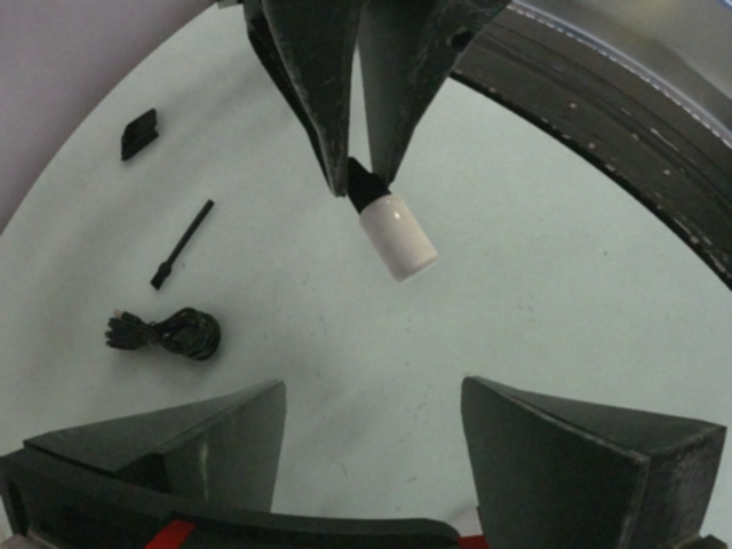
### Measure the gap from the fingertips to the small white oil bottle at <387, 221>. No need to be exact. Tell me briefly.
My estimate: 7 centimeters.

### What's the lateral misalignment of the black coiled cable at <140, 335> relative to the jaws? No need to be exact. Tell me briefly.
Maybe 16 centimeters left.

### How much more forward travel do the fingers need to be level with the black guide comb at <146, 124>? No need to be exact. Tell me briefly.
Looks like 18 centimeters.

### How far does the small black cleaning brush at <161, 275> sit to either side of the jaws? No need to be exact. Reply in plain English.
Roughly 16 centimeters left for the small black cleaning brush at <161, 275>.

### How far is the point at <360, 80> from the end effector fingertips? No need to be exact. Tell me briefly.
I'd put it at 26 centimeters.

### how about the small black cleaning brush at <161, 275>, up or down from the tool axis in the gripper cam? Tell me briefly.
Up, toward the small black cleaning brush at <161, 275>.

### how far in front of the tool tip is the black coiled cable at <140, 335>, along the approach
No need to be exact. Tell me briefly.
I'd say 11 centimeters.

